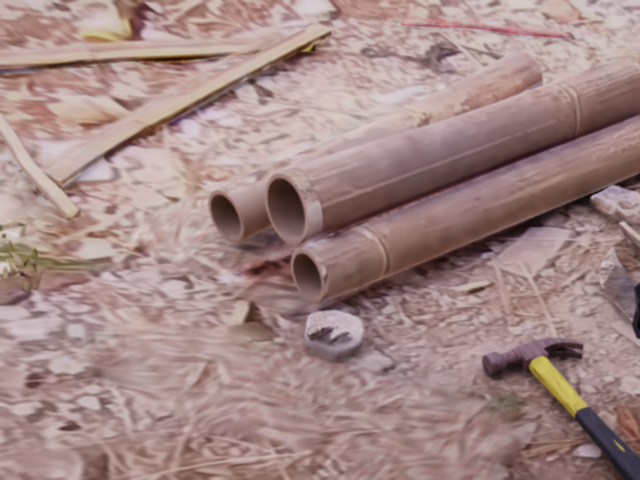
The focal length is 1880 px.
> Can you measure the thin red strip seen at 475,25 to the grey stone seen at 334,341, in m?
About 0.81 meters.
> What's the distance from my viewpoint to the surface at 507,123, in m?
It's roughly 2.23 meters from the lens.
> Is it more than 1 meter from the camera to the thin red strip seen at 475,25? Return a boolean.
True
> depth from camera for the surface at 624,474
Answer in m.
The surface at 624,474 sits about 1.87 meters away.
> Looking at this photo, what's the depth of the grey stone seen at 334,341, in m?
2.05 meters from the camera.
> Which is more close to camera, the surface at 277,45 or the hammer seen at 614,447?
Going with the hammer seen at 614,447.
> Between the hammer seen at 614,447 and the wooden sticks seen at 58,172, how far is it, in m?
Somewhere around 0.83 meters.
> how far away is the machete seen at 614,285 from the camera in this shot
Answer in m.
Maybe 2.15 meters.
